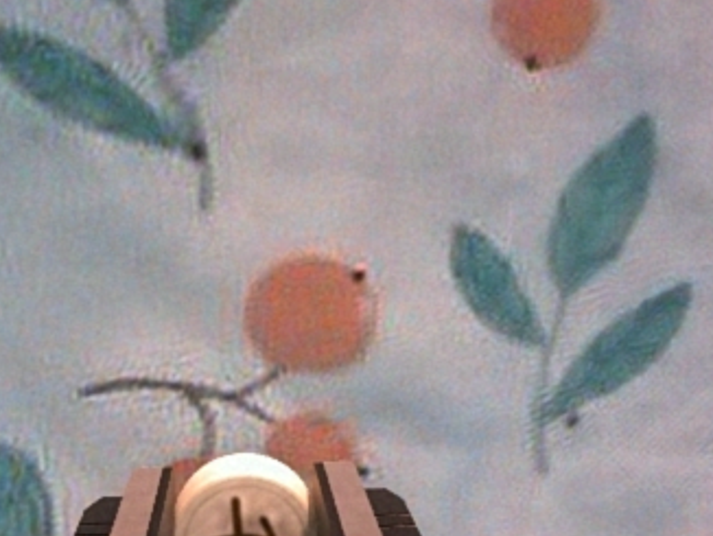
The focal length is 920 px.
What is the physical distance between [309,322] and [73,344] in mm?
53

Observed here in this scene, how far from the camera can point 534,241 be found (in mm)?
205

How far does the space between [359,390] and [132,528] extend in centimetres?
8.8

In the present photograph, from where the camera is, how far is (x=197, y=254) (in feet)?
0.65

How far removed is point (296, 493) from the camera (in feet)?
0.49

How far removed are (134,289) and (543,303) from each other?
0.09 metres

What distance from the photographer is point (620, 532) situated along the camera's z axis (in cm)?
21.7

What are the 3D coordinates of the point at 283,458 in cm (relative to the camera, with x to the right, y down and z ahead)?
(-1.7, 4.3, 20.7)

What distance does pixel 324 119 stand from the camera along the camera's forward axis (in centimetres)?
19.8

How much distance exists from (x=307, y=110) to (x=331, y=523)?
0.10 metres

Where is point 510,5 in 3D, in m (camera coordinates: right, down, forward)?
(0.031, -0.054, 0.198)

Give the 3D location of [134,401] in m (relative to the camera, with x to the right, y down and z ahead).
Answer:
(-0.050, 0.030, 0.202)

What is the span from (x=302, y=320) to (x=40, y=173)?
2.57 inches

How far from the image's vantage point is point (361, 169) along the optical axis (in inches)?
7.87

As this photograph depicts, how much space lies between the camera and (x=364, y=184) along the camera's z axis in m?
0.20

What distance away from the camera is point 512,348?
0.683 feet

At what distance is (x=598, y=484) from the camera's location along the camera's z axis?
215 millimetres

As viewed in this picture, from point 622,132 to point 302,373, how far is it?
0.279 ft
